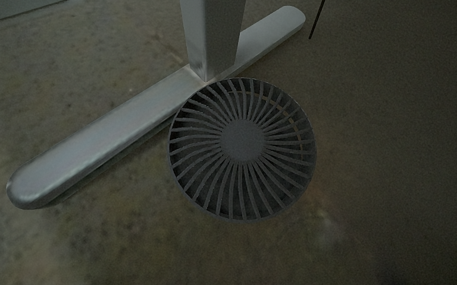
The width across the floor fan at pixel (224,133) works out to 20cm.
